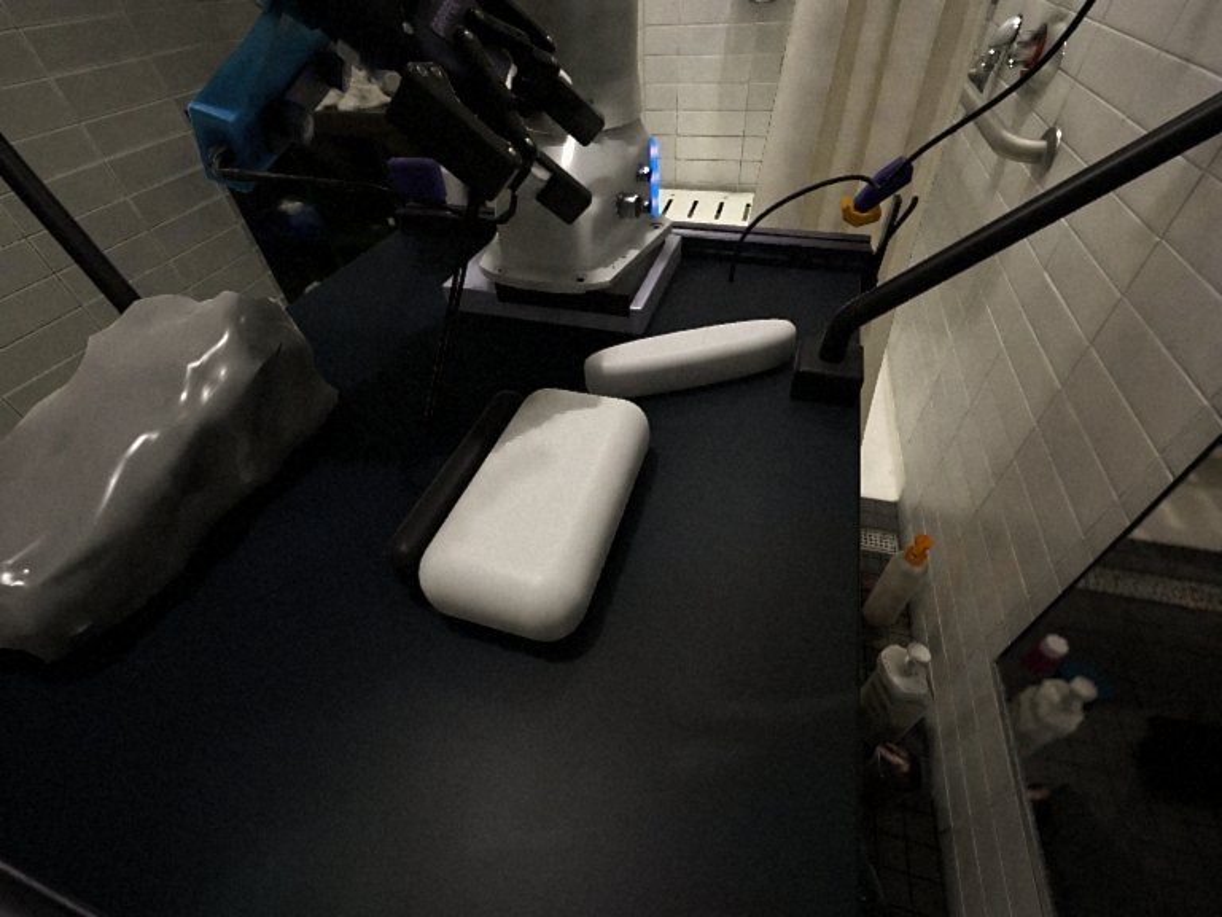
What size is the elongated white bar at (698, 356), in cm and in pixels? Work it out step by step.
Real size: about 17.6 cm
Endpoints: (585, 379), (795, 337)
Size in pixels = sqrt((795 - 585)^2 + (379 - 337)^2) = 214 px
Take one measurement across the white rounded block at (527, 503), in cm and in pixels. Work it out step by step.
Real size: about 11.5 cm
Endpoints: (440, 471), (614, 536)
Size in pixels = sqrt((614 - 440)^2 + (536 - 471)^2) = 186 px
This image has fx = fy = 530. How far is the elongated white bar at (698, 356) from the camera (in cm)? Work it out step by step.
Depth = focal length * real size / size in pixels = 530 * 17.6 / 214 = 43.6 cm
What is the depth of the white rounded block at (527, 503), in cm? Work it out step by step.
Depth = focal length * real size / size in pixels = 530 * 11.5 / 186 = 32.8 cm
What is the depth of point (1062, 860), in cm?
63.9
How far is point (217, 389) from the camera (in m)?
0.335
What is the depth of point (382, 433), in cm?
42.4
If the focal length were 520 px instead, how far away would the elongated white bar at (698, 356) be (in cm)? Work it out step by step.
Depth = focal length * real size / size in pixels = 520 * 17.6 / 214 = 42.8 cm
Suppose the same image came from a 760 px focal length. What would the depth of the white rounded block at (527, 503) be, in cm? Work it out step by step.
Depth = focal length * real size / size in pixels = 760 * 11.5 / 186 = 47.0 cm
